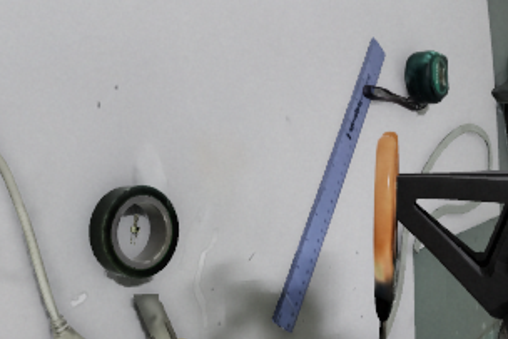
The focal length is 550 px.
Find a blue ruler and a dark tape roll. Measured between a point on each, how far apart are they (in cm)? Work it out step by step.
Blue ruler: pixel (293, 301), depth ≈ 47.5 cm
Dark tape roll: pixel (161, 234), depth ≈ 35.1 cm
Gap across the image ≈ 10.5 cm
Depth gap = 47.5 - 35.1 = 12.4 cm
Distance = sqrt(gap across the image^2 + depth gap^2) = sqrt(10.5^2 + 12.4^2) = 16.2 cm
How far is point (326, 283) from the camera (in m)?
0.515
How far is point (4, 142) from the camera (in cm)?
27.9
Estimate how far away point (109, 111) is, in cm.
33.2
